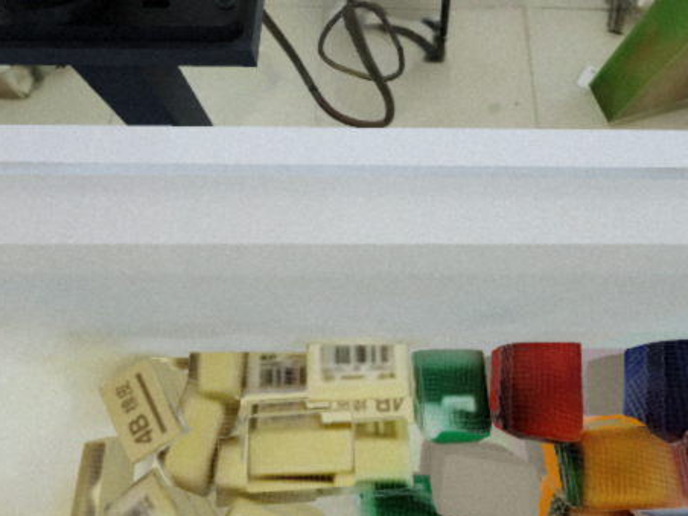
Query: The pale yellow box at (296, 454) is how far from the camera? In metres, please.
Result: Around 0.115m.
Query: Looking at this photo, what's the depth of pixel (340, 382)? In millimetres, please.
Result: The depth is 117mm.
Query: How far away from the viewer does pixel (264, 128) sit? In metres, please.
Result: Approximately 0.060m.
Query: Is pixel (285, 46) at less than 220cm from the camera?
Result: Yes.
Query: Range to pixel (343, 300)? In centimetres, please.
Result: The depth is 7.8cm.
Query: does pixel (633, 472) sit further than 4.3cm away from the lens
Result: Yes.
